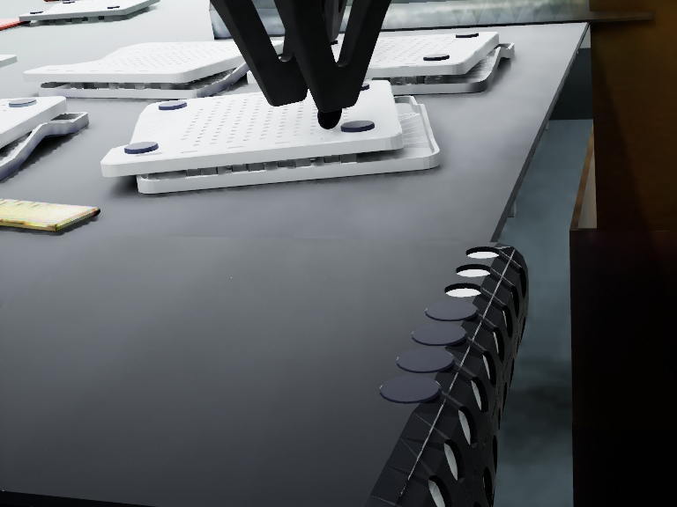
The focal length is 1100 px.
- Would you say the white plate at (410, 64) lies more than 29 centimeters from where the camera is?
- yes
- Compute the norm of the vector from pixel (656, 70) to the white tv box cover at (148, 67). Roughly is fine. Reply in plain English.
- Going straight from pixel (656, 70) to the white tv box cover at (148, 67) covers 31 centimeters.
- Give an estimate of the distance between pixel (145, 299) and the white plate at (410, 64). Roughly is fine. Reply in plain English.
- Measured in 3D, the distance from pixel (145, 299) to the white plate at (410, 64) is 25 centimeters.
- Find the distance between the white tv box cover at (148, 67) and the camera. Roughly is fine. Reply in plain English.
- The depth of the white tv box cover at (148, 67) is 54 centimeters.
- Which object lies further away from the lens, pixel (145, 299) or pixel (509, 164)? Reply in plain English.
- Between pixel (145, 299) and pixel (509, 164), the more distant from the lens is pixel (509, 164).
- Between pixel (333, 166) and pixel (264, 242), which is further from where the shot was taken? Reply in plain English.
- Of pixel (264, 242) and pixel (333, 166), the camera is farther from pixel (333, 166).
- Estimate the distance from the camera to pixel (251, 301). Roughly is fine. Reply in plain English.
- The distance from the camera to pixel (251, 301) comes out to 25 centimeters.
